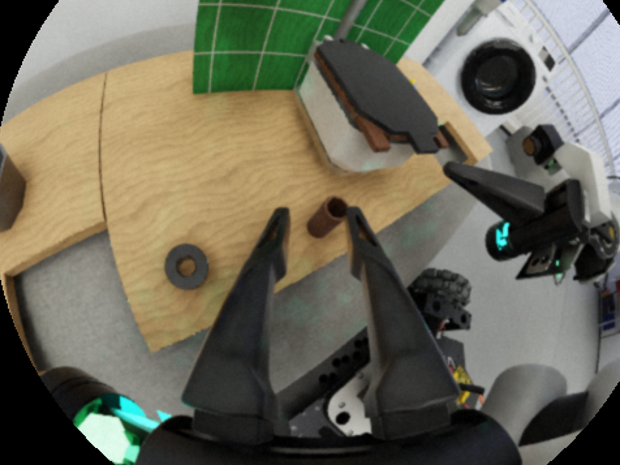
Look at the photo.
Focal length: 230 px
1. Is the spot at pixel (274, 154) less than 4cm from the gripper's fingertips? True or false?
false
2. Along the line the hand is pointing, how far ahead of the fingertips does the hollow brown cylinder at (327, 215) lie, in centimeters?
about 1.8cm
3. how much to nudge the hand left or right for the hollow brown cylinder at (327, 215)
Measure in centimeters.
right: 0.3cm
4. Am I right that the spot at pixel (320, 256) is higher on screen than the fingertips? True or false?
false
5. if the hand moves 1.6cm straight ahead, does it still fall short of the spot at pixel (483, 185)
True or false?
true
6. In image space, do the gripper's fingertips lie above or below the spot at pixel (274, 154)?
below
